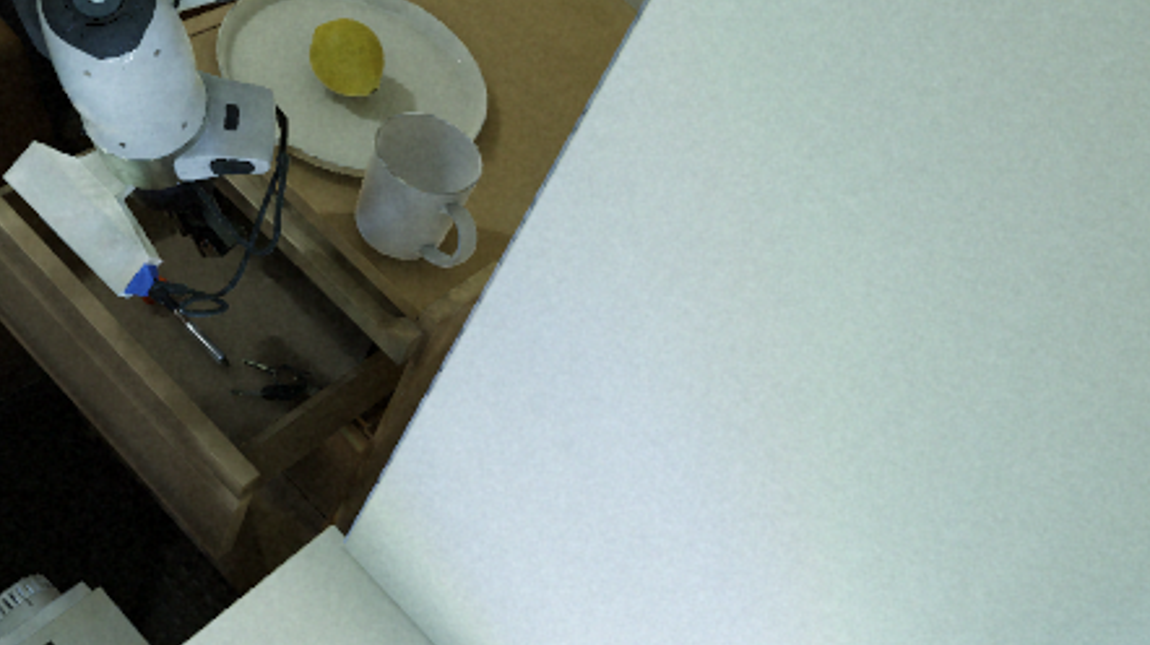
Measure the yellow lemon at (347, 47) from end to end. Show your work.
Actual span: about 7.0 cm
Edge pixels: (347, 18), (347, 95)
Span in the image = 95 - 18 = 77 px
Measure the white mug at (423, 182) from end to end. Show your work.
Actual span: about 12.3 cm
Edge pixels: (409, 259), (436, 117)
Span in the image = sqrt((436 - 409)^2 + (259 - 117)^2) = 145 px
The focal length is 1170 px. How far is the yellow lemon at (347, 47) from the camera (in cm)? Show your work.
Depth = focal length * actual span / span in the image = 1170 * 7.0 / 77 = 106.4 cm
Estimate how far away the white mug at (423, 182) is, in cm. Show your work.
Depth = focal length * actual span / span in the image = 1170 * 12.3 / 145 = 99.2 cm
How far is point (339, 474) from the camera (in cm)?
116.1
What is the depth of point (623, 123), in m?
0.473
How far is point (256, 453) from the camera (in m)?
0.963
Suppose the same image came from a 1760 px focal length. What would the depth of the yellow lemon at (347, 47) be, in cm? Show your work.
Depth = focal length * actual span / span in the image = 1760 * 7.0 / 77 = 160.0 cm
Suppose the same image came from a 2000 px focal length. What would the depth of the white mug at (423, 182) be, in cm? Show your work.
Depth = focal length * actual span / span in the image = 2000 * 12.3 / 145 = 169.7 cm
